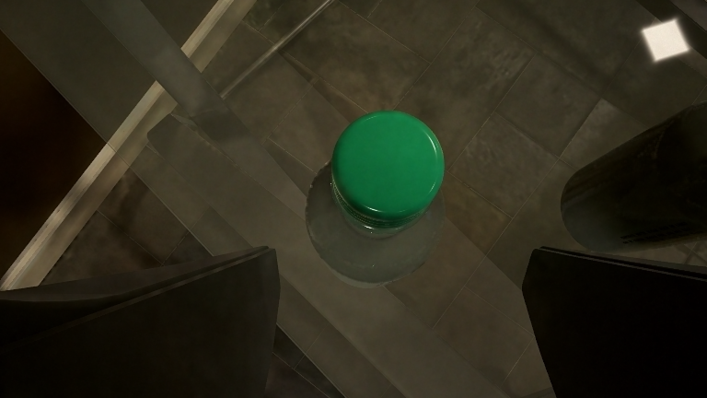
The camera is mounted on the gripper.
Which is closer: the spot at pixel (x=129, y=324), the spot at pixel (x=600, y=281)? the spot at pixel (x=129, y=324)
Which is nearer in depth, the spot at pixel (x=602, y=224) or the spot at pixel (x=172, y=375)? the spot at pixel (x=172, y=375)
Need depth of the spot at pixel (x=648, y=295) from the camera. approximately 6.4 cm
